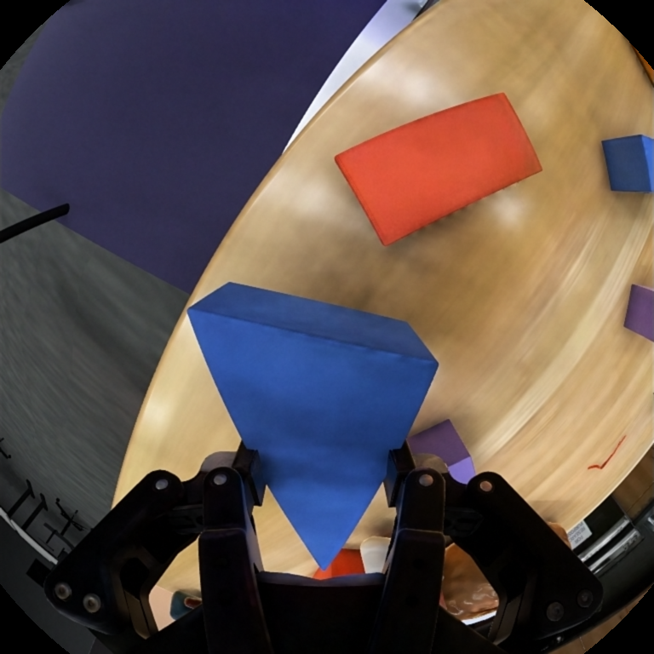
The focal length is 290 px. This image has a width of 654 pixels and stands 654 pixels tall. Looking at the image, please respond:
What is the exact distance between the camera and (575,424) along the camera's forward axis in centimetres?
17.5

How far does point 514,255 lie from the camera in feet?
0.437

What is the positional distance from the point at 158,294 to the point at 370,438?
137.1 cm

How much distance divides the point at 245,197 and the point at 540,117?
9.30 inches

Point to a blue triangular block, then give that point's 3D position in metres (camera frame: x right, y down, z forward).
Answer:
(341, 428), at (0.004, 0.032, 0.086)

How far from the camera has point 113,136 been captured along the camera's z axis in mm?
201

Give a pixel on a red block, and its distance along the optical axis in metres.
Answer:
[487, 161], 0.082 metres

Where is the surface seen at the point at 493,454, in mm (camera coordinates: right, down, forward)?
(129, 98, 181)

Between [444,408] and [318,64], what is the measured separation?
30.4 cm

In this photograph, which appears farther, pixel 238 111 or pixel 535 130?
pixel 238 111

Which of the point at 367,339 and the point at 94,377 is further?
the point at 94,377

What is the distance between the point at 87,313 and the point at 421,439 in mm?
1768

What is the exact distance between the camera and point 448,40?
92mm

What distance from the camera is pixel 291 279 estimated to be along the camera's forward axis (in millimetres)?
140

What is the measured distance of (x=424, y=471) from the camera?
0.248ft

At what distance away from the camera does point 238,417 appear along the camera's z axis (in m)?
0.085

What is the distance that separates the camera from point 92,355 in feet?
4.269

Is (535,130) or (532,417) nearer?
(535,130)

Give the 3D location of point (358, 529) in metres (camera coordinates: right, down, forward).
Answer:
(0.028, 0.179, 0.209)
